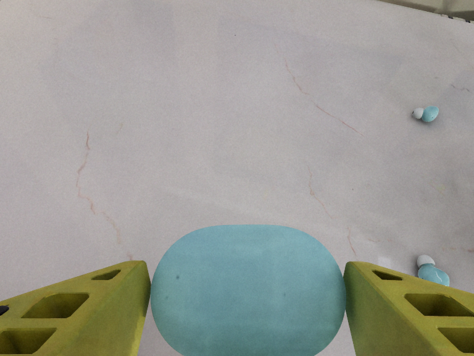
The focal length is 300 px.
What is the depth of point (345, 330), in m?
0.215
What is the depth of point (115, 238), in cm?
23.4
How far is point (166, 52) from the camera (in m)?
0.369
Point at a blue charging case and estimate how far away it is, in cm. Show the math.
Location: (260, 293)
Edges: (150, 290), (345, 290)
Size in pixels = 345 - 150 = 195 px
Physical size ≈ 5.9 cm
Distance from the camera = focal length * physical size / size in pixels = 300 * 5.9 / 195 = 9.1 cm
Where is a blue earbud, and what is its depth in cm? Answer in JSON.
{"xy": [432, 114], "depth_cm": 33.6}
